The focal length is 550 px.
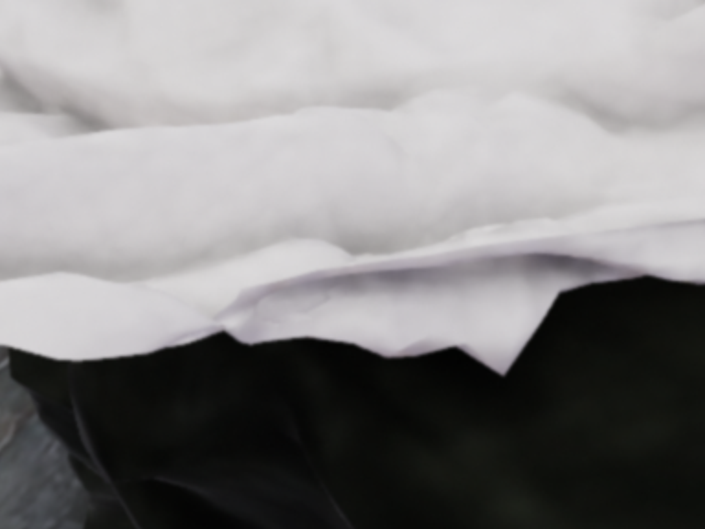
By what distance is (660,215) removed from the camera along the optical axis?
2.27 inches

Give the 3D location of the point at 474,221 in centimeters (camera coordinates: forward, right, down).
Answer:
(6.3, 1.4, -0.5)

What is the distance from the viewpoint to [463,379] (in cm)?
6.8

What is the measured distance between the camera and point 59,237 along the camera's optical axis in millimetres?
47

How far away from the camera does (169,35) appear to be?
0.104 metres

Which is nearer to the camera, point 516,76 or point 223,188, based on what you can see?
point 223,188

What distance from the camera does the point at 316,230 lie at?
57 mm

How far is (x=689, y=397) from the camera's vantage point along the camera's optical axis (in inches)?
2.41

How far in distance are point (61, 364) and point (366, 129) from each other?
0.079 m

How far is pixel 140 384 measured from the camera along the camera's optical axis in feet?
0.298

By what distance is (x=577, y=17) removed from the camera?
83 mm

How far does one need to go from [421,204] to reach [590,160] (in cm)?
2.5

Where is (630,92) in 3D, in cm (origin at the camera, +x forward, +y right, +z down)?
(7.8, 3.9, -2.5)

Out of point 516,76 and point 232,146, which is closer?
point 232,146

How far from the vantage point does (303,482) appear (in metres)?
0.078

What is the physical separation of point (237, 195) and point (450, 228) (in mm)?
24

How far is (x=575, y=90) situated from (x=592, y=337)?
0.121 ft

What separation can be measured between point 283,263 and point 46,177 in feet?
0.070

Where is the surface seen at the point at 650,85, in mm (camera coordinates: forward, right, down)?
(76, 41, -25)

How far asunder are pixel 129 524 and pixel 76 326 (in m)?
0.121
